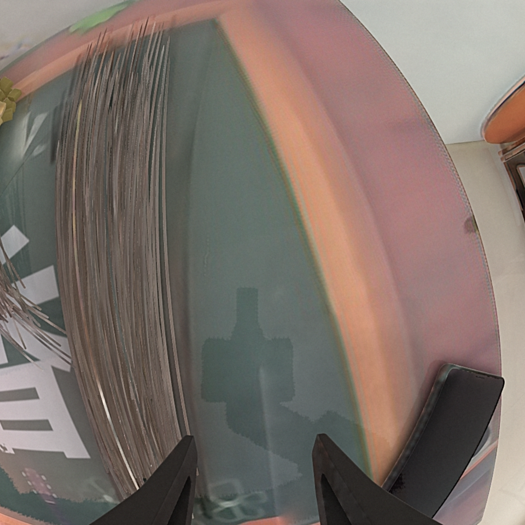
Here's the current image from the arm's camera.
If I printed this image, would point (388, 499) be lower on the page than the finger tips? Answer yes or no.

yes

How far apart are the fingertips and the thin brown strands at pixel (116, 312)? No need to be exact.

10cm

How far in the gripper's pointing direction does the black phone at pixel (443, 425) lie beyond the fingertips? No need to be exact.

3cm

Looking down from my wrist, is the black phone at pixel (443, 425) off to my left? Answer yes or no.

no

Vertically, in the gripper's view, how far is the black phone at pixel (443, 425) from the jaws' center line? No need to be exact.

down: 6cm

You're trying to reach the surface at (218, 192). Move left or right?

left

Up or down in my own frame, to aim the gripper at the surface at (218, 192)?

up

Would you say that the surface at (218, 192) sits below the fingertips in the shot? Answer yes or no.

no

